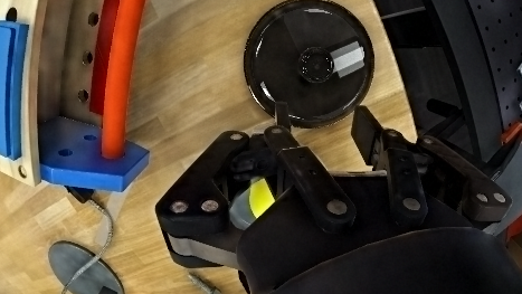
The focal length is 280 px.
The side offset from the fingertips to pixel (x=471, y=0) works out to eighteen centimetres right.
Of pixel (x=478, y=77) and the black pot lid @ (x=300, y=66), the manipulator's fingertips sit nearer to the black pot lid @ (x=300, y=66).
Seen from the hand camera, aiming at pixel (x=471, y=0) calls for a shift up.
Counting only the direction the gripper points, pixel (x=471, y=0) is ahead of the jaw tips by ten centimetres.
